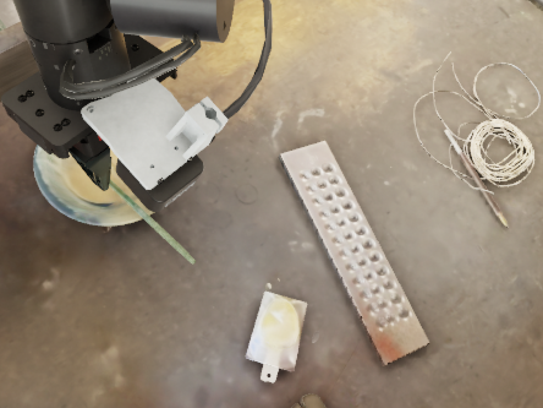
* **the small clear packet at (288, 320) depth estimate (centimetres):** 55.6
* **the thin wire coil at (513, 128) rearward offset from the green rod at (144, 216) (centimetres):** 14.0
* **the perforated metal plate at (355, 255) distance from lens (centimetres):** 59.8
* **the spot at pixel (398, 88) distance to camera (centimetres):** 69.9
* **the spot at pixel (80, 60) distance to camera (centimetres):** 40.9
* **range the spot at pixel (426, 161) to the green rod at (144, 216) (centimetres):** 27.6
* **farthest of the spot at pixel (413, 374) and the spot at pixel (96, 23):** spot at pixel (413, 374)
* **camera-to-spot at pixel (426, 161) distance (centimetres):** 66.5
